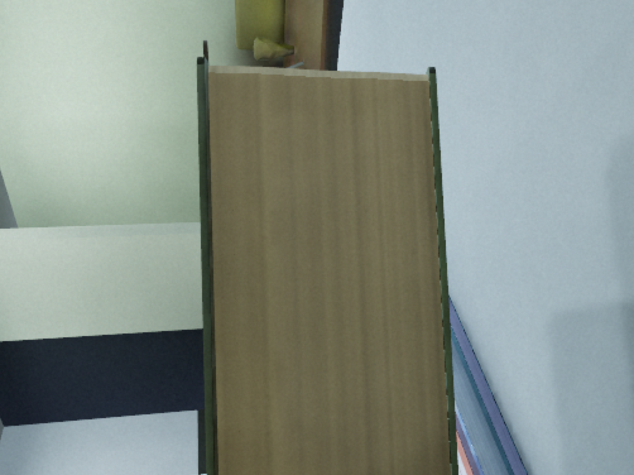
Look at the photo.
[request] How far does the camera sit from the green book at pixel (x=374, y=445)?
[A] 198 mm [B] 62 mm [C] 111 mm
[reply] B
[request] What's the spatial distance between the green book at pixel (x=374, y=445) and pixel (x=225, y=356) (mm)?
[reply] 17 mm
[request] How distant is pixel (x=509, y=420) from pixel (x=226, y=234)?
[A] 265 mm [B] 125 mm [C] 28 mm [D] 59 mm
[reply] A
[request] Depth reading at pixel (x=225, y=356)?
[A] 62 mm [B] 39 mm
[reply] A
